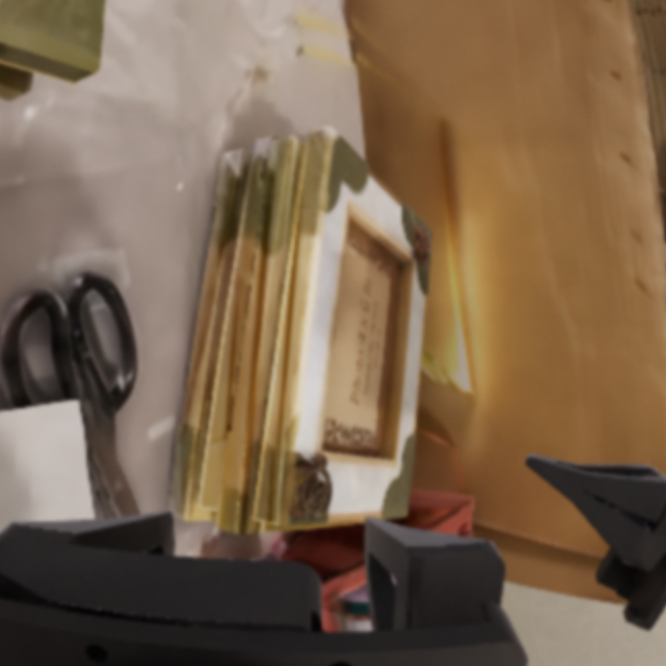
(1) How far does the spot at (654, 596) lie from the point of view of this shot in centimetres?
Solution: 26.5
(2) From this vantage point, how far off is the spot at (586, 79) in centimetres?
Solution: 42.7
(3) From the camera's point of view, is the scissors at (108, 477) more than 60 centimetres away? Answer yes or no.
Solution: No
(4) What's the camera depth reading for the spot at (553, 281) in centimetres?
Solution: 49.4
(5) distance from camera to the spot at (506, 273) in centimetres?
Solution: 53.5
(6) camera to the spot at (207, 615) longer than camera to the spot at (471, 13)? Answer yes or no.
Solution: No
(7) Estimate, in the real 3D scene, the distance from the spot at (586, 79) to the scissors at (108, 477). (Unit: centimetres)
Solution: 44.0
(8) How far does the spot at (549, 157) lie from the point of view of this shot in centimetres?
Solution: 48.0
